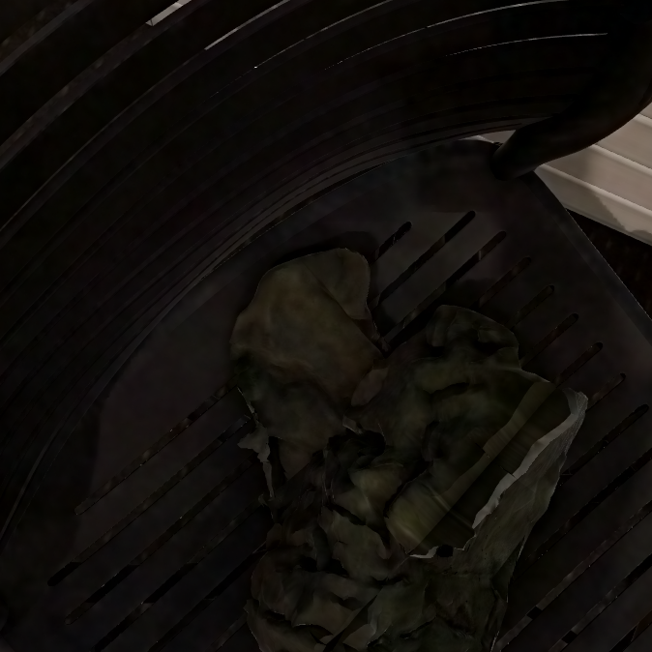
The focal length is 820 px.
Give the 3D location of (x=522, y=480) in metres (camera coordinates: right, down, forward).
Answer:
(0.116, 0.091, 0.488)

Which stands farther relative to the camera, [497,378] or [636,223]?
[636,223]

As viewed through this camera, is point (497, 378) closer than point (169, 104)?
No

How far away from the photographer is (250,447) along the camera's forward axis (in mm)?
529

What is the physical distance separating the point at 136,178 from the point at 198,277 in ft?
0.52

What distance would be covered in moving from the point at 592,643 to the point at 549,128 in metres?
0.34

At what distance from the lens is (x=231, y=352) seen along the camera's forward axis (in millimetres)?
559

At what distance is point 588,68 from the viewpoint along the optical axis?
0.42m

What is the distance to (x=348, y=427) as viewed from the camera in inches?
20.82

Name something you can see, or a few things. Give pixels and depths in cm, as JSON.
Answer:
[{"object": "camouflage cloth", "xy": [385, 518], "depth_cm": 45.5}]

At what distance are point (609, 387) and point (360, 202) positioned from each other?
1.977 feet

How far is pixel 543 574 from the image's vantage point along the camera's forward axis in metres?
0.56

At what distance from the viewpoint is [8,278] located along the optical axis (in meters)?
0.29

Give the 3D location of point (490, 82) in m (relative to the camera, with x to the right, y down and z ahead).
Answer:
(0.083, -0.123, 0.416)

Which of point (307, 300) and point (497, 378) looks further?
point (307, 300)

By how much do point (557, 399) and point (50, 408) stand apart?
270 millimetres

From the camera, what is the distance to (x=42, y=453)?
0.44 meters

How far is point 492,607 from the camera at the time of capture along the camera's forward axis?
525 mm
